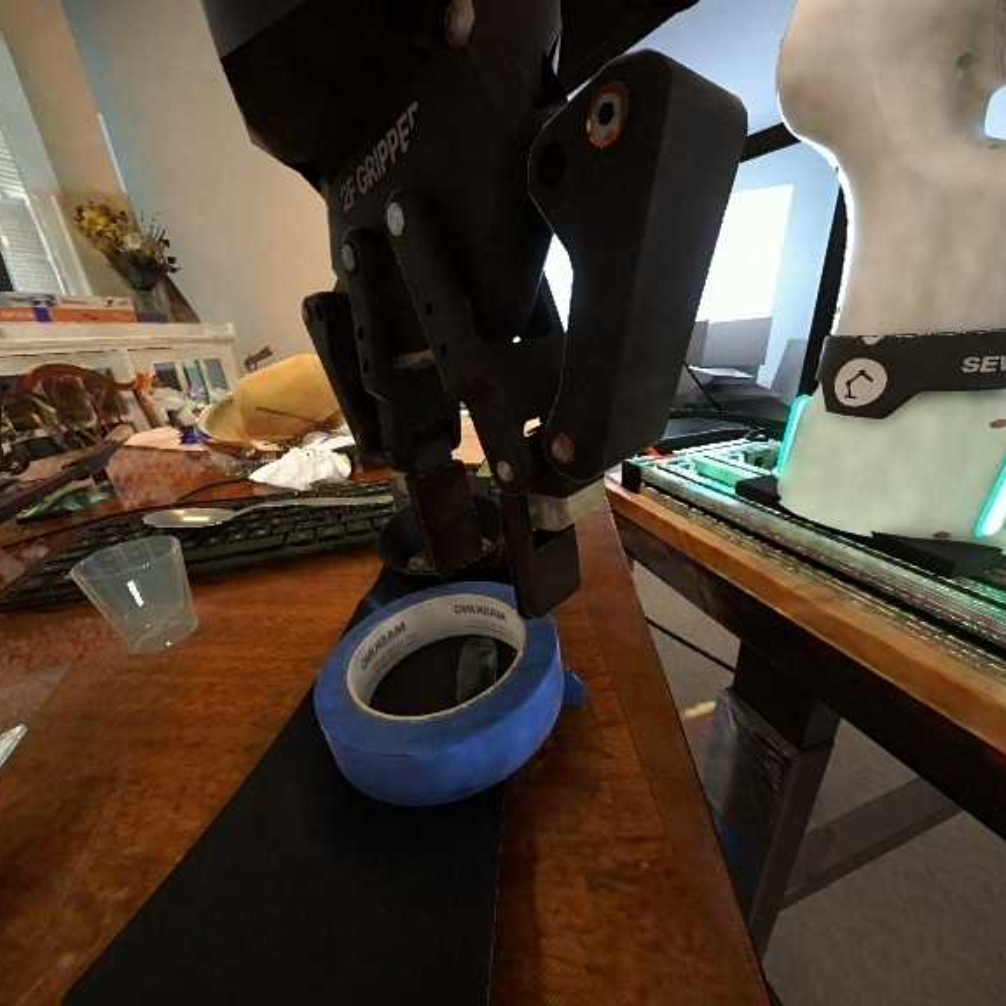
<question>I need to know which is nearer the camera, the clear cup or the metal spoon. Tell me briefly.</question>
<answer>The clear cup is in front.</answer>
<question>Tell me how wide the blue tape roll located at [402, 776] is. Tell me briefly.</question>
<answer>roughly 9.5 cm</answer>
<question>How long is the clear cup, as best you can tell? Tell me briefly.</question>
<answer>Maybe 7.1 cm.</answer>
<question>Camera-to-blue tape roll located at [402, 776] range? Tell me briefly.</question>
<answer>13.7 cm, roughly.</answer>
